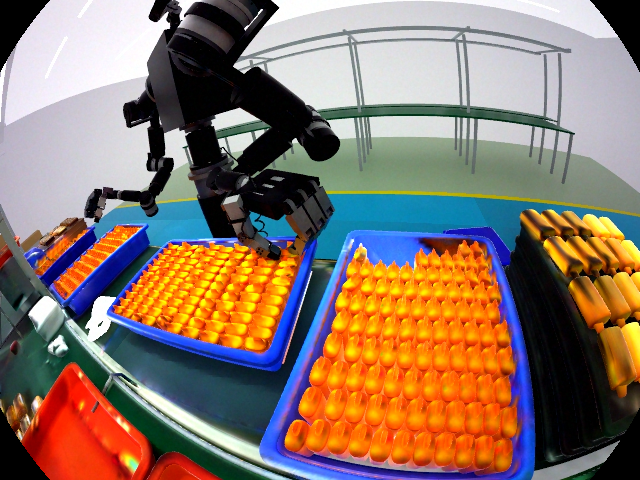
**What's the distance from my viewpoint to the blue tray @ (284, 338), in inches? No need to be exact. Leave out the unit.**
13

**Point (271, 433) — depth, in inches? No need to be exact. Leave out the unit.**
9

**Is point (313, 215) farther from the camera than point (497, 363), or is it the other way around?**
point (313, 215)

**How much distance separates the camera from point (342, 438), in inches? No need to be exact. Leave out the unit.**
8

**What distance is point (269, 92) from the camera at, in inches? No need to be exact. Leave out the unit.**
14

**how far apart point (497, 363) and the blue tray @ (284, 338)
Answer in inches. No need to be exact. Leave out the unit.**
12

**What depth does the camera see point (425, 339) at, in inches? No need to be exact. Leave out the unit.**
12

